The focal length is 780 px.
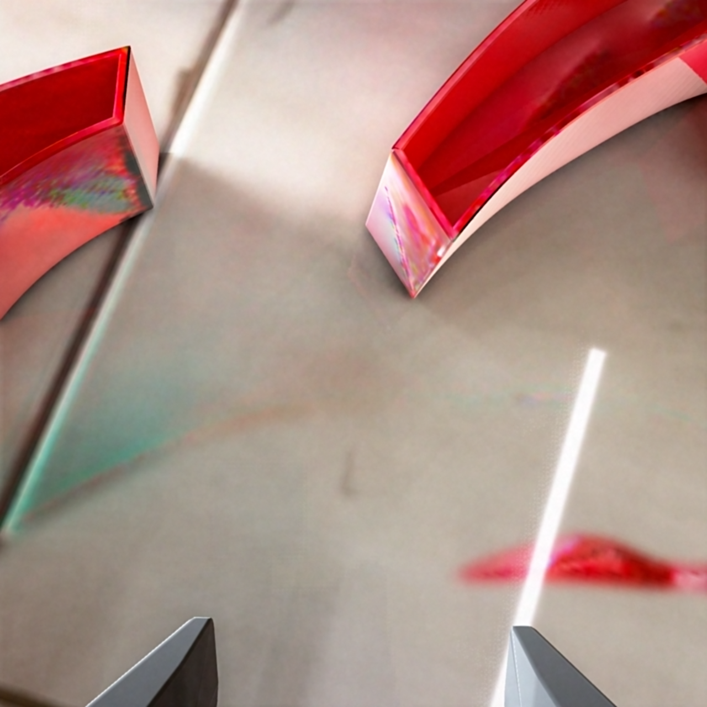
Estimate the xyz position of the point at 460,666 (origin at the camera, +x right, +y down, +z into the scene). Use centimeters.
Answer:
(2.4, 7.0, 17.6)

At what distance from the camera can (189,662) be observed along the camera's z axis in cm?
9.6

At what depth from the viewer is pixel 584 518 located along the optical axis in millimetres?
186

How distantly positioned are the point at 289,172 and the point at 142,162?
0.130 ft

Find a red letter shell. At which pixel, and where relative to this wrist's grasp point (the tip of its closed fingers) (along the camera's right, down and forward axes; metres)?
(561,93), offset (0.053, -0.111, 0.092)

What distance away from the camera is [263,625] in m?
0.173

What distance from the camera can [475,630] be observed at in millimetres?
178

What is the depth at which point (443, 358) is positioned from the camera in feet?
0.621

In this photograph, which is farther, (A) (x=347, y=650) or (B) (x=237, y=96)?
(B) (x=237, y=96)

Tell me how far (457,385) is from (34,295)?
0.332ft

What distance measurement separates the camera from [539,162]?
174 mm

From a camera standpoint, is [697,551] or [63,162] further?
[697,551]

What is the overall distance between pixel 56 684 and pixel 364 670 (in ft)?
0.216

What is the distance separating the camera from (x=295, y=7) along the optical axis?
0.203 metres

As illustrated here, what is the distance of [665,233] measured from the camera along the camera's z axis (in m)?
0.202

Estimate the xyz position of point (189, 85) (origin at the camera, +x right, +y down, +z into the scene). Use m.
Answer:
(-0.041, -0.067, 0.196)

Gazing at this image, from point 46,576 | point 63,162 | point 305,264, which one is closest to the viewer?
point 63,162

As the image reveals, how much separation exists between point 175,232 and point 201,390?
0.039m
